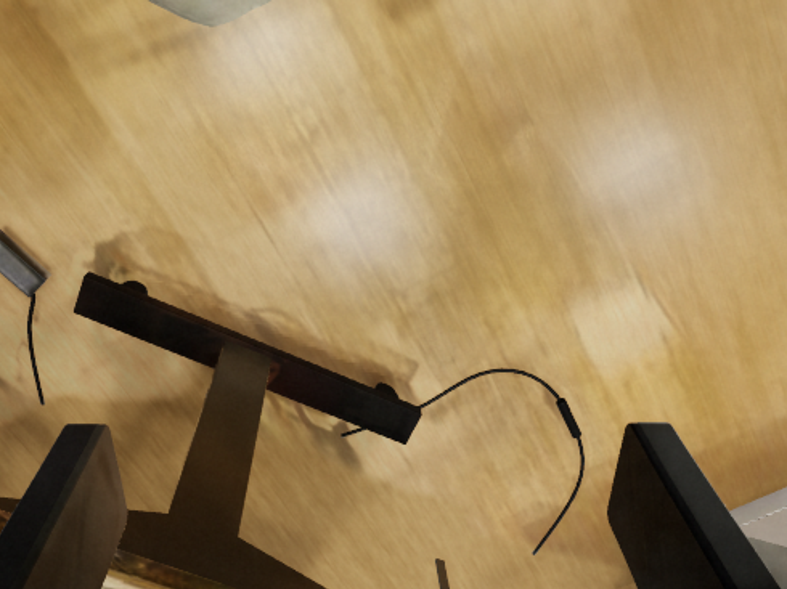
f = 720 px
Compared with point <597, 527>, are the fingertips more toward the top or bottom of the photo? top
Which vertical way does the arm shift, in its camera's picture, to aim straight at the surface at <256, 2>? up
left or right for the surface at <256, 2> left
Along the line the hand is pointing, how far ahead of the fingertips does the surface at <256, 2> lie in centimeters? 11.3
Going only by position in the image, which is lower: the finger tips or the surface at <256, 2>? the finger tips
